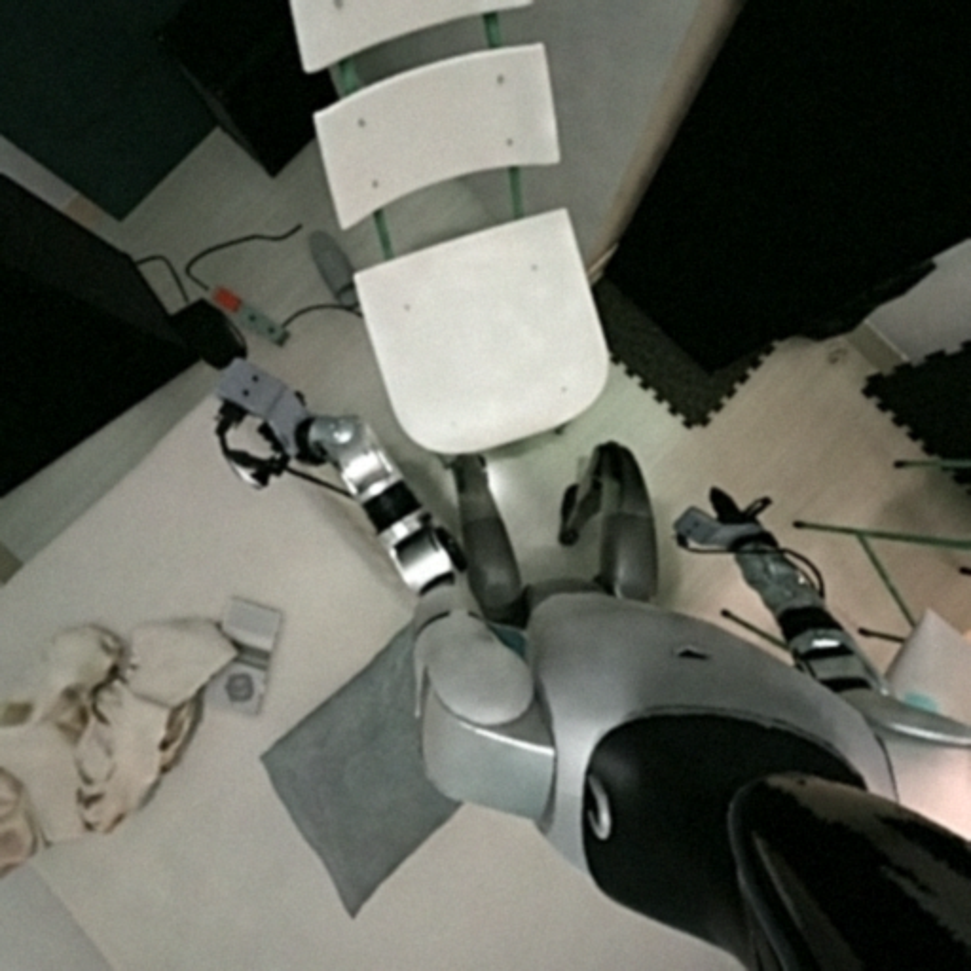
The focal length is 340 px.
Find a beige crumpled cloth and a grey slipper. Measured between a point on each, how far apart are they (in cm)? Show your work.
Beige crumpled cloth: pixel (109, 746), depth ≈ 60.5 cm
Grey slipper: pixel (340, 283), depth ≈ 105.1 cm
Gap in the image plane ≈ 112.0 cm
Depth gap = 105.1 - 60.5 = 44.6 cm
Straight-line distance = sqrt(gap in the image plane^2 + depth gap^2) = sqrt(112.0^2 + 44.6^2) = 120.6 cm
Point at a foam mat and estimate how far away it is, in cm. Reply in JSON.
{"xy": [672, 365], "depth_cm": 108.8}
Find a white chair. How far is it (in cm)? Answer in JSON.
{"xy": [444, 327], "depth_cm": 69.0}
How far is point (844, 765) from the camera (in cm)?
18.5
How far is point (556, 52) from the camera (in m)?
0.617
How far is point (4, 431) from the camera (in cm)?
92.3
